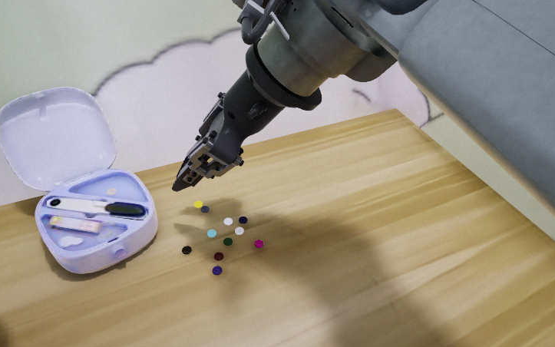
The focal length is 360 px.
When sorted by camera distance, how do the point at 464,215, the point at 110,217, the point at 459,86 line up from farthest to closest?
1. the point at 464,215
2. the point at 110,217
3. the point at 459,86

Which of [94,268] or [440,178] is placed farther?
[440,178]

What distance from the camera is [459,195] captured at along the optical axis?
20.92 inches

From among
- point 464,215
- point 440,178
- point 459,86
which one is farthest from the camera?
point 440,178

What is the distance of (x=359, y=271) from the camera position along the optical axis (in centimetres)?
42.8

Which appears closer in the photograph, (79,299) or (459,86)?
(459,86)

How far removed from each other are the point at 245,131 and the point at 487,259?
34.8cm

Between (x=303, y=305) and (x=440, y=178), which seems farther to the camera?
(x=440, y=178)

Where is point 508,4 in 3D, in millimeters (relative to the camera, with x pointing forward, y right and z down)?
(166, 106, -78)

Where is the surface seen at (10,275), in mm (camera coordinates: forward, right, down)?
(392, -291, 111)

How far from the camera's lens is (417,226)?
0.48m

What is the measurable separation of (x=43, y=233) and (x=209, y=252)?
178 millimetres

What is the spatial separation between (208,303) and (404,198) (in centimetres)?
30.7

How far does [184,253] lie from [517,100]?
0.36m

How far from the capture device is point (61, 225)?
1.295ft

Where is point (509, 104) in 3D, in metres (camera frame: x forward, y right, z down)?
(0.162, 0.103, -0.031)

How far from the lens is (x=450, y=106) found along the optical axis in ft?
0.60

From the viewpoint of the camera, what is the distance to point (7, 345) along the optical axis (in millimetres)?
342

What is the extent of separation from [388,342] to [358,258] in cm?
9.9

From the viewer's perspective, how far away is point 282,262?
428mm

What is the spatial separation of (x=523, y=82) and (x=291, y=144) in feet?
1.43

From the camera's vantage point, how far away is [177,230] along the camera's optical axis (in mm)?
450

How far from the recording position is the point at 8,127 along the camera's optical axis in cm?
41.0
